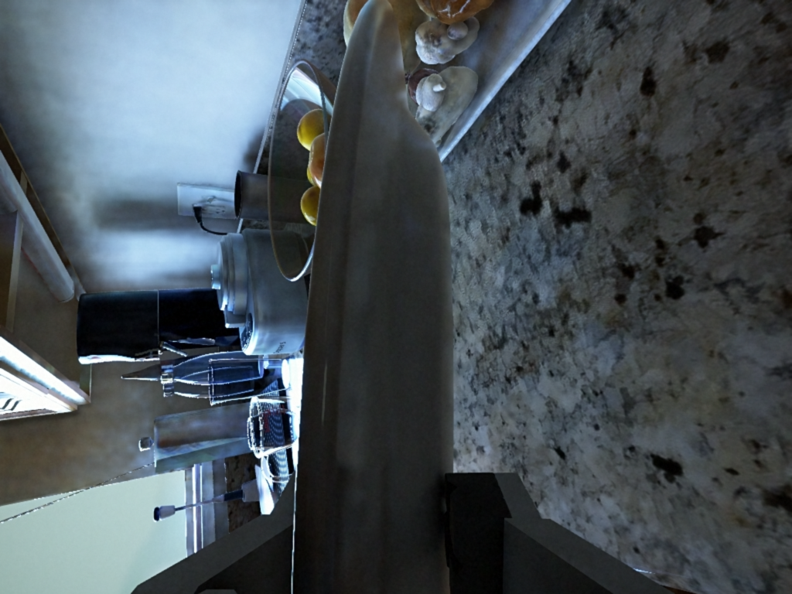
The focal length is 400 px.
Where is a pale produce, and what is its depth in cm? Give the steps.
Pixel: (450, 97)
Endpoints: (419, 83), (461, 113)
Apparent size = √((461 − 419)² + (113 − 83)²) = 52 px
Physical size ≈ 4.8 cm
Distance = focal length × physical size ÷ apparent size = 400 × 4.8 ÷ 52 = 36.9 cm
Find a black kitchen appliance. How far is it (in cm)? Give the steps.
Pixel: (196, 317)
Endpoints: (156, 290), (159, 356)
Apparent size = √((159 − 156)² + (356 − 290)²) = 66 px
Physical size ≈ 15.5 cm
Distance = focal length × physical size ÷ apparent size = 400 × 15.5 ÷ 66 = 93.9 cm
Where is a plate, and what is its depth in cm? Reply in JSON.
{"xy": [341, 535], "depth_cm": 4.7}
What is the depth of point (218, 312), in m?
0.963
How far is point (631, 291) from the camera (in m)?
0.255
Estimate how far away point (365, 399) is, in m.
0.058
